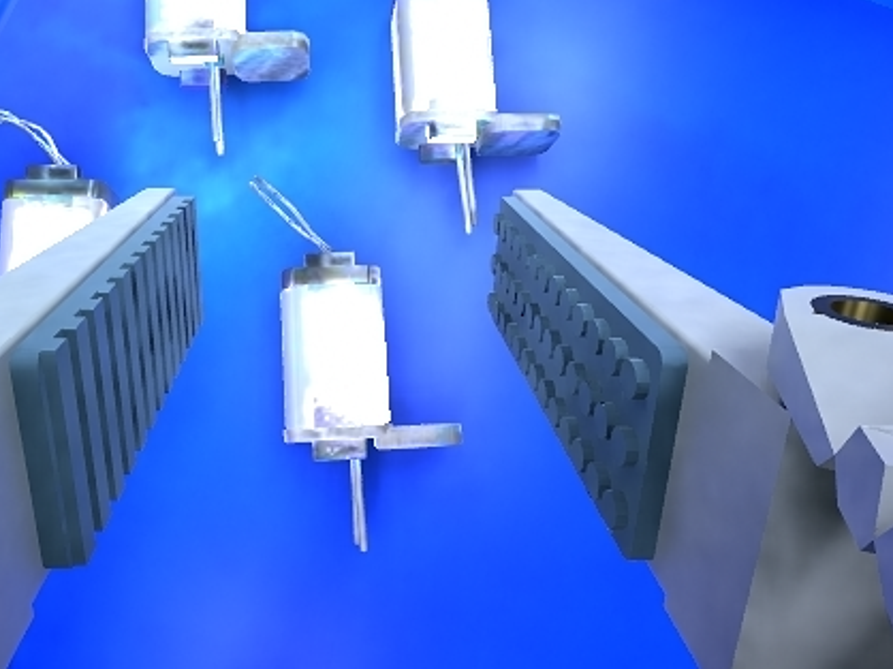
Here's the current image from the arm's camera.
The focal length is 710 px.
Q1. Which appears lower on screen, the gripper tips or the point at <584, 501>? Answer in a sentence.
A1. The point at <584, 501> is lower in the picture.

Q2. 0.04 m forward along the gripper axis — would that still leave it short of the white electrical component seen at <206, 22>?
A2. yes

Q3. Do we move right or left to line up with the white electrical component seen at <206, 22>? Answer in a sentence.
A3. Aligning the TCP with the white electrical component seen at <206, 22> requires a shift to the left.

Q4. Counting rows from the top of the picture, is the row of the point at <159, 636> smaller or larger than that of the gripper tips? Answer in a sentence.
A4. The row number is larger for the point at <159, 636>.

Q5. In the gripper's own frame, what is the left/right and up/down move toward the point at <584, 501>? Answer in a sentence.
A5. To line the gripper up with the point at <584, 501> in its own frame, it should move 0.061 m right and 0.082 m down.

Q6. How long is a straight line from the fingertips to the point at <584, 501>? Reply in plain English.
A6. Straight-line range from the fingertips to the point at <584, 501>: 0.114 m.

